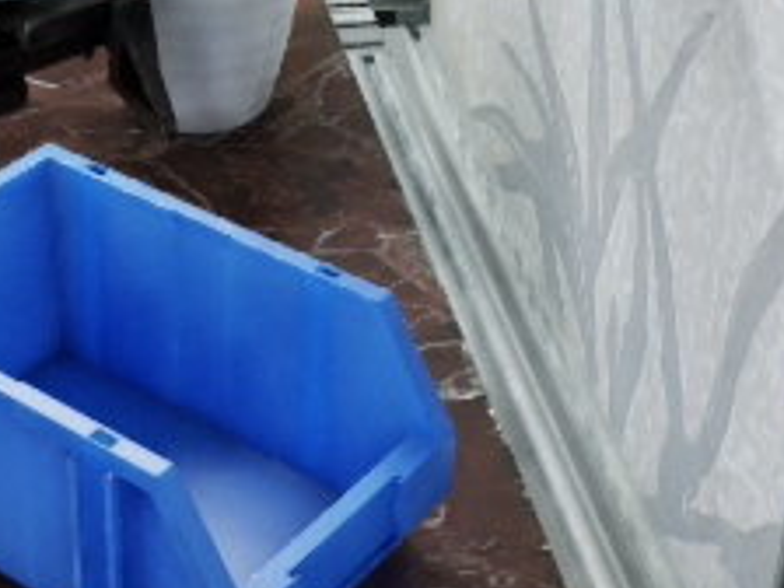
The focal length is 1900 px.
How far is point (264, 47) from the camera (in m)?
1.117
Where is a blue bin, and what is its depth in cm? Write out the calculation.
Position in the image: (295, 453)
Opposite edges: (8, 577), (230, 220)
Apparent size = √((230 − 8)² + (577 − 220)²) = 420 px
True size ≈ 17.7 cm
Distance = focal length × true size ÷ apparent size = 1900 × 17.7 ÷ 420 = 80.1 cm
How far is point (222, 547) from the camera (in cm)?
82.2
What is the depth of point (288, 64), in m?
1.227
